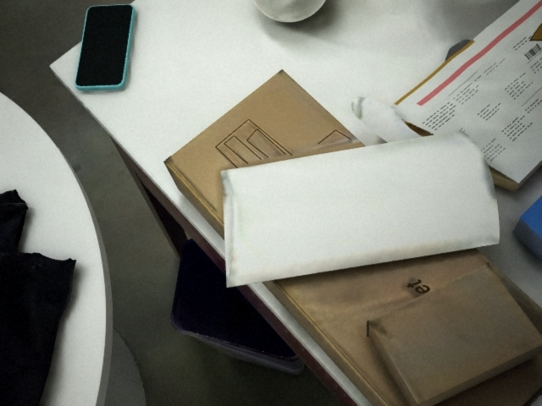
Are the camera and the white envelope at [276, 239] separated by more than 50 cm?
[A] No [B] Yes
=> [B]
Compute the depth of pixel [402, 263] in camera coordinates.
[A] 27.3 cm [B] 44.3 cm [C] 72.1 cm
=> [C]
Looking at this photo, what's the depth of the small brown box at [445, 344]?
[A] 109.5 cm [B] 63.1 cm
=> [B]
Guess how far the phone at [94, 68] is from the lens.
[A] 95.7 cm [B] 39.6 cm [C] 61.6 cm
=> [A]
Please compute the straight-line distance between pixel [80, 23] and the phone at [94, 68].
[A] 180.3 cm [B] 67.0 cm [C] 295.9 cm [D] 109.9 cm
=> [D]
